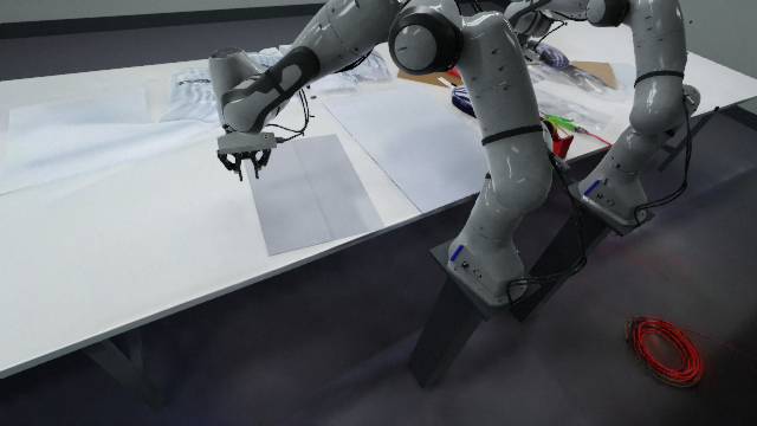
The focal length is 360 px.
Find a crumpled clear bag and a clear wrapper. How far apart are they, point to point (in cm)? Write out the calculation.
Crumpled clear bag: at (582, 81), depth ≈ 184.3 cm
Clear wrapper: at (597, 120), depth ≈ 162.9 cm
Gap across the image ≈ 26.3 cm
Depth gap = 184.3 - 162.9 = 21.4 cm
Distance = √(gap across the image² + depth gap²) = √(26.3² + 21.4²) = 33.9 cm
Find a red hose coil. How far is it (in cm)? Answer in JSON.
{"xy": [646, 366], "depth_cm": 161.1}
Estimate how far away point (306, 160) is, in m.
1.19
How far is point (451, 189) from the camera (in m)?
1.17
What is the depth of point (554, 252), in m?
1.42
